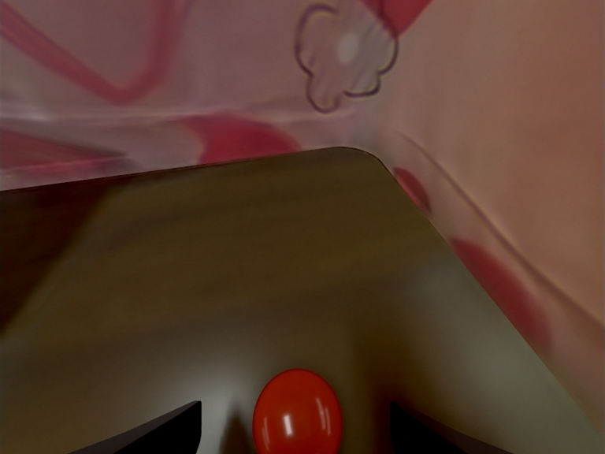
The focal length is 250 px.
Depth-wise, of the point at (283, 411) and the point at (188, 449), the nearer is the point at (188, 449).
Measured from the camera, the point at (278, 451) is 4 inches away.
The distance from the point at (407, 409) to the point at (314, 437) is 2 inches.
Checking the point at (407, 409) against the point at (293, 385), the one with less depth is the point at (407, 409).
Going straight from the point at (293, 385) to the point at (397, 423) covers 2 inches.
The camera's distance to the point at (397, 423) comes out to 3 inches.
The camera sees the point at (314, 437) at a depth of 4 inches.
